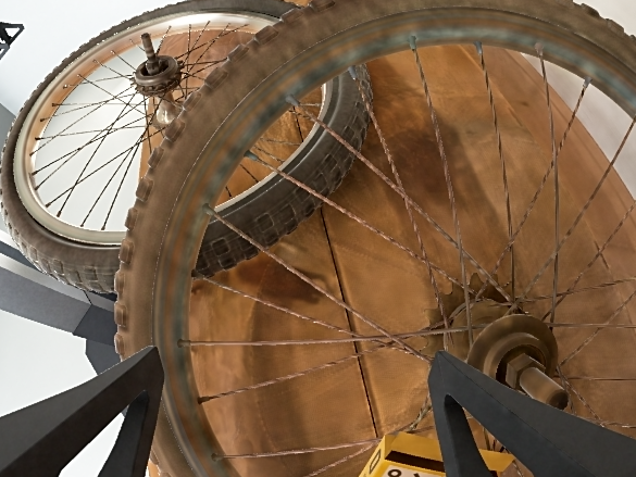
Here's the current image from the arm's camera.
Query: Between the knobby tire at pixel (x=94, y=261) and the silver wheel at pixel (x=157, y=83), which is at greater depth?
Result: the silver wheel
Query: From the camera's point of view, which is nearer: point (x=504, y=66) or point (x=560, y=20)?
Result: point (x=560, y=20)
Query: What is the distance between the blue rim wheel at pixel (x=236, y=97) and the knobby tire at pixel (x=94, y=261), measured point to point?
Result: 187mm
